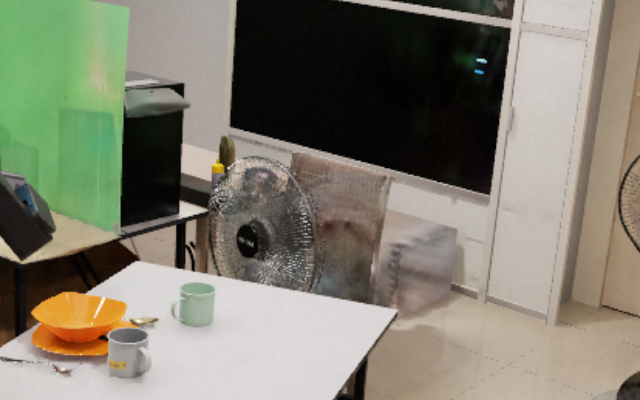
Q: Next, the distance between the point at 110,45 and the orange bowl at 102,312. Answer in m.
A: 0.90m.
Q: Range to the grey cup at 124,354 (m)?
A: 2.26m.
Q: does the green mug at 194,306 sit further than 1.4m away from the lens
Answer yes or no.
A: Yes.
